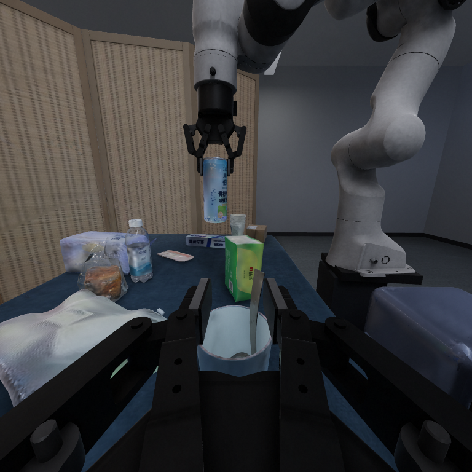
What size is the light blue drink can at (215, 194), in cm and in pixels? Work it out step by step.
Actual size ≈ 14.3 cm
Endpoints: (215, 157), (215, 223)
Size in pixels = 223 - 157 = 66 px
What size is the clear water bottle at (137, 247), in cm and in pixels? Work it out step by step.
Actual size ≈ 14.3 cm
Endpoints: (135, 227), (142, 282)
Size in pixels = sqrt((142 - 135)^2 + (282 - 227)^2) = 55 px
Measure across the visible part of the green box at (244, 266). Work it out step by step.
Actual size ≈ 15.5 cm
Endpoints: (244, 235), (244, 300)
Size in pixels = 300 - 235 = 65 px
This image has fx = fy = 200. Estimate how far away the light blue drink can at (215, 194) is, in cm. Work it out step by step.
Depth = focal length * actual size / size in pixels = 200 * 14.3 / 66 = 43.3 cm
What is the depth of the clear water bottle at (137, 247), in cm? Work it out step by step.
Depth = focal length * actual size / size in pixels = 200 * 14.3 / 55 = 52.0 cm
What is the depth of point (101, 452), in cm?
18.7
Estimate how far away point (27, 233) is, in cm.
90.7
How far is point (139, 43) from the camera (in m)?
0.972
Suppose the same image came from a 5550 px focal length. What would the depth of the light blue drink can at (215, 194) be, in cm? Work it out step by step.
Depth = focal length * actual size / size in pixels = 5550 * 14.3 / 66 = 1202.5 cm
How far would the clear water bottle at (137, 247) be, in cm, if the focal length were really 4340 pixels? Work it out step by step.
Depth = focal length * actual size / size in pixels = 4340 * 14.3 / 55 = 1128.4 cm
